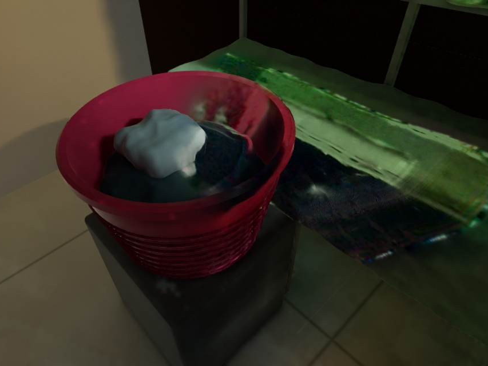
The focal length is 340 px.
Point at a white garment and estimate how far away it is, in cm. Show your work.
Position in the image: (158, 153)
Opposite edges: (130, 161), (195, 122)
Span in the image = √((195 - 130)² + (161 - 122)²) = 76 px
Physical span ≈ 11.2 cm
Depth = focal length · physical span / span in the image = 340 · 11.2 / 76 = 50.1 cm
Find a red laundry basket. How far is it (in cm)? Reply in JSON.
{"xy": [166, 227], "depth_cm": 40.2}
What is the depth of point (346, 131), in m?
0.525
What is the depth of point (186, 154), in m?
0.478
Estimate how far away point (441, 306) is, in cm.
46.8
